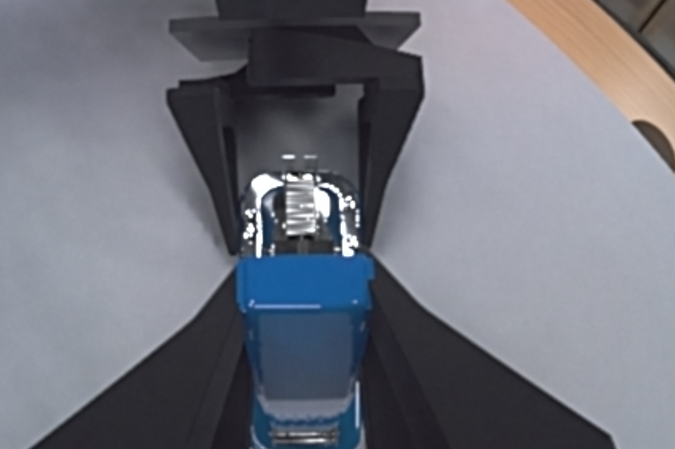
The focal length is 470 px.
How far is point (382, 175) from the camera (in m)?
0.196
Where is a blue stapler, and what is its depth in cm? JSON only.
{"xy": [300, 406], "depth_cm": 11.3}
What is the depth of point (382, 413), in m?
0.088
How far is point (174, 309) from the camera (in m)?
0.210
